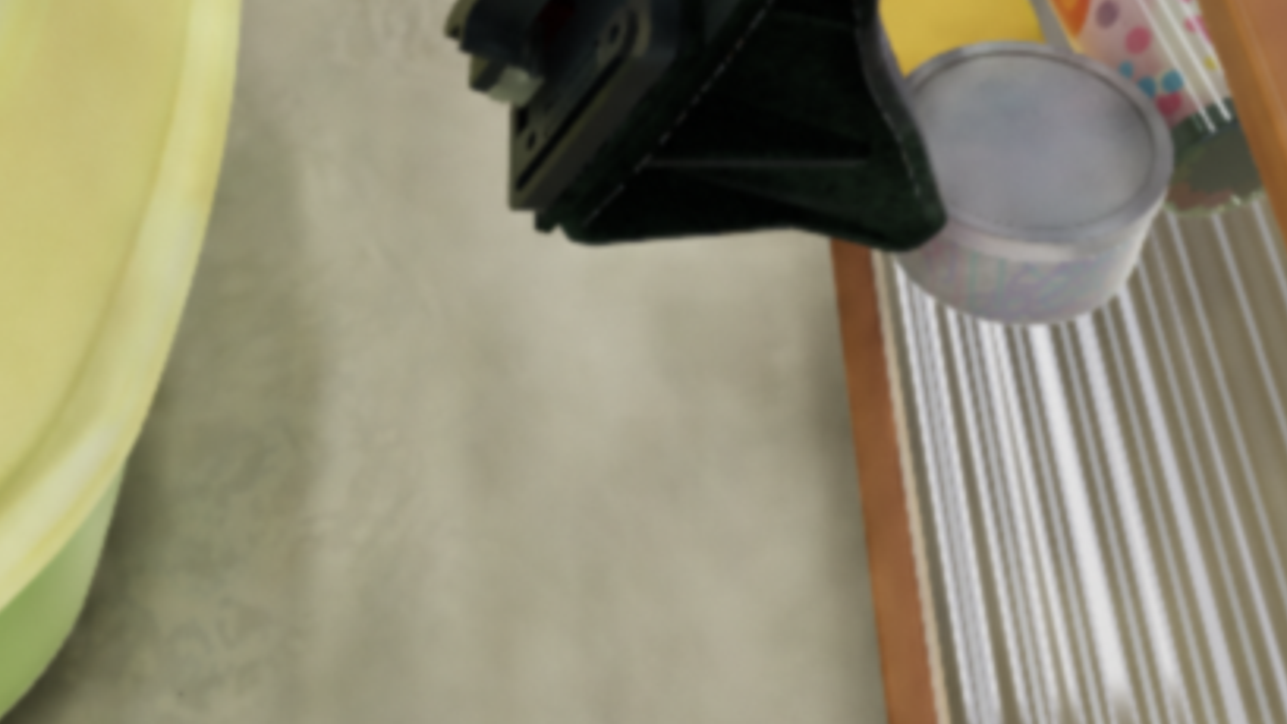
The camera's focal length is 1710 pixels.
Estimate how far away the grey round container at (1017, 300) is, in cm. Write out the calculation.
Physical span ≈ 4.7 cm
Edge pixels: (912, 282), (1128, 275)
Apparent span = √((1128 - 912)² + (282 - 275)²) = 216 px
Distance = focal length × physical span / apparent span = 1710 × 4.7 / 216 = 37.2 cm
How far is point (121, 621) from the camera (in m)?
0.353
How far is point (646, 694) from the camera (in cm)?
34.2
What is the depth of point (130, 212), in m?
0.304
